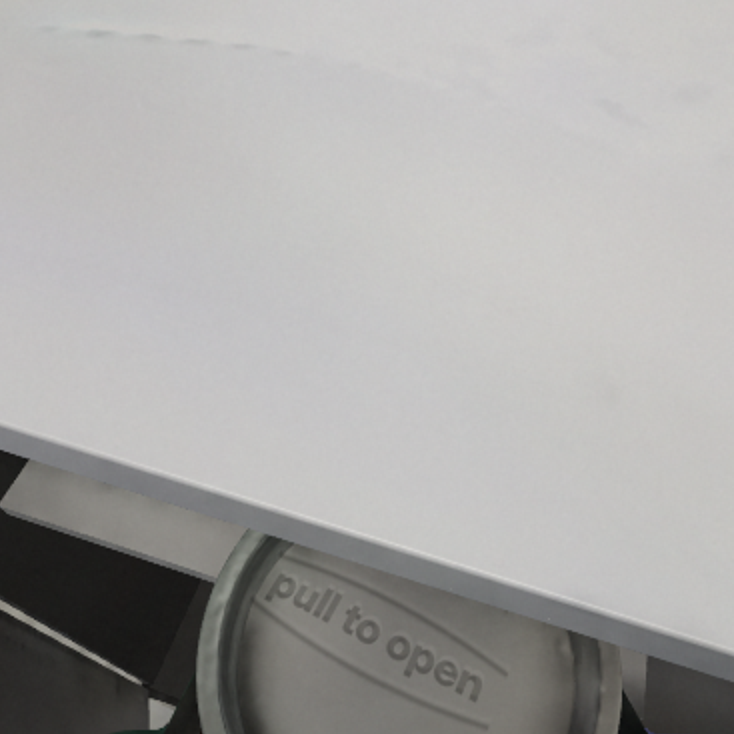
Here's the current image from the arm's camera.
[request] Let me know the depth of the spot at (425, 345). Give it in centimetres. Roughly is fine. Leave out the unit.
[reply] 8
[request] Which is farther away in this picture, the spot at (7, 691) or the spot at (659, 577)?
[reply] spot at (7, 691)
[request] I'd like to know the distance between the spot at (303, 377) and the spot at (131, 363). Give it in centimetres. Roughly is fine. Leave out the unit.
[reply] 2
